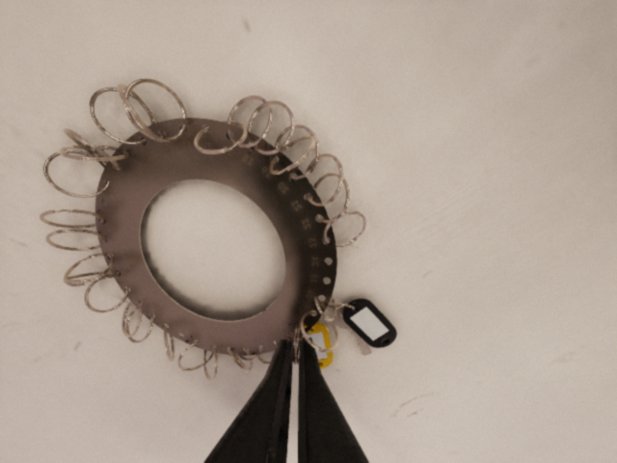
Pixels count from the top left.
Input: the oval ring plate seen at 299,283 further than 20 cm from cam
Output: no
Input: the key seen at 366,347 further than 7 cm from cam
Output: yes
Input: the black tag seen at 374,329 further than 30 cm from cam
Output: no
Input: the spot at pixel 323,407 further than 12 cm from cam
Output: no
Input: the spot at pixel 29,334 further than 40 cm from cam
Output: no
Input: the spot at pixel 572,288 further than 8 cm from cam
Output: yes
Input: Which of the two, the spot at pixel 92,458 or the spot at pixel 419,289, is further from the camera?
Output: the spot at pixel 92,458
